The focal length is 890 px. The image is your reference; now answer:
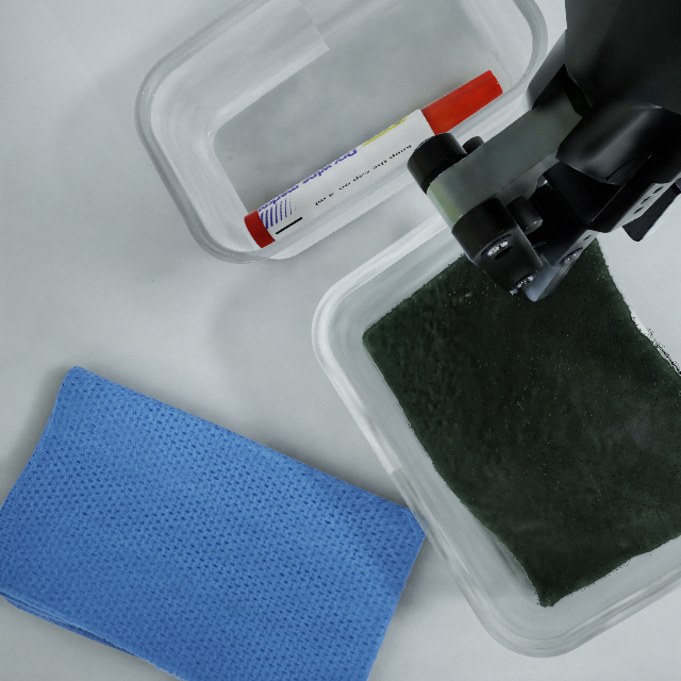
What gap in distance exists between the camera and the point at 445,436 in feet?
1.269

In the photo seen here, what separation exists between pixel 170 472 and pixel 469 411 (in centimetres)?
14.7

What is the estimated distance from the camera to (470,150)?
192mm

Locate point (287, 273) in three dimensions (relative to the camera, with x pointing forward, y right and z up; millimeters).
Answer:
(440, -26, 33)

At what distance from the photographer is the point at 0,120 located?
49.2 centimetres

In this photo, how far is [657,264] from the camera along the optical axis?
1.301ft

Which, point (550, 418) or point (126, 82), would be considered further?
point (126, 82)

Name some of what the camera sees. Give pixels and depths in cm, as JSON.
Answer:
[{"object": "blue cloth", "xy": [170, 485], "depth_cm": 42.3}]

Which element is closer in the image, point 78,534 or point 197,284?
point 78,534

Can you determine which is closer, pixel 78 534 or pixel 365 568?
pixel 365 568

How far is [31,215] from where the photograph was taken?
1.575 feet

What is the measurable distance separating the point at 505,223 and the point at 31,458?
334mm

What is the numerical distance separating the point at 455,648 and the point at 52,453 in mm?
214

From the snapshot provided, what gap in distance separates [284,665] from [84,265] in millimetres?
227

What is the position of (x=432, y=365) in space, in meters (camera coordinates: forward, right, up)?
(0.388, 0.040, -0.011)

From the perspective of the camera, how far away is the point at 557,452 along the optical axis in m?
0.352

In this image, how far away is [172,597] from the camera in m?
0.410

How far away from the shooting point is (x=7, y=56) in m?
0.495
